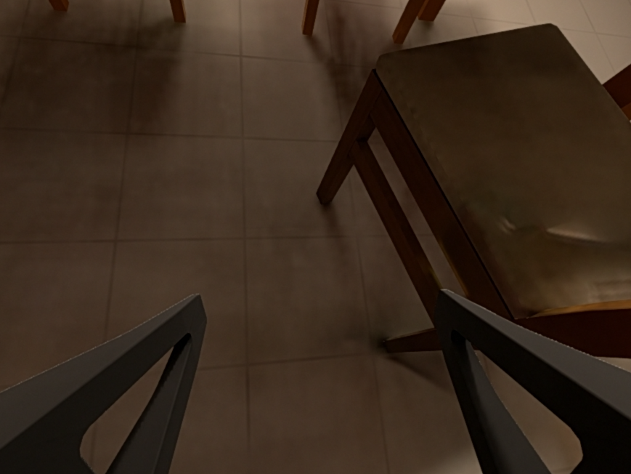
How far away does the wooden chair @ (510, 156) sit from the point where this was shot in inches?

roughly 16.0 inches

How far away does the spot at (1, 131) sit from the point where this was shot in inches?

roughly 26.9 inches

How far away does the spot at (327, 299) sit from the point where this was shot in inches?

roughly 28.3 inches

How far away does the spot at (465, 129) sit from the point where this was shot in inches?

roughly 16.0 inches

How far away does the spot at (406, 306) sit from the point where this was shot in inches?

roughly 29.7 inches

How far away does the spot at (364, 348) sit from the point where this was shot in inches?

roughly 27.5 inches

